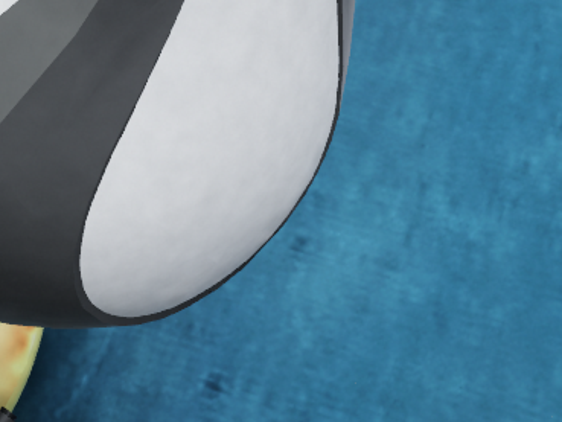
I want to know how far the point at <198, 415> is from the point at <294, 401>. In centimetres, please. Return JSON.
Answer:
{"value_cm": 3.0}
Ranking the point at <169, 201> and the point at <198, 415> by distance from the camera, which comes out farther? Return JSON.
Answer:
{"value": "point at <198, 415>"}
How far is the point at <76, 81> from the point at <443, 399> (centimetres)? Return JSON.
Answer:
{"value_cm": 33.6}
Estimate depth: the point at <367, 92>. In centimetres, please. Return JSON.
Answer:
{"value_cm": 78.1}
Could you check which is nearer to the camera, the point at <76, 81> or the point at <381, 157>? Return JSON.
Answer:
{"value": "point at <76, 81>"}
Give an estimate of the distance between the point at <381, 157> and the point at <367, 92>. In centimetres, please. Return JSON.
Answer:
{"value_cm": 2.3}
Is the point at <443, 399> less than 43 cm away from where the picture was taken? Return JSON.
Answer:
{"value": false}
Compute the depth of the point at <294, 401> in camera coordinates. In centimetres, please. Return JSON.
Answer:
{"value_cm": 75.0}
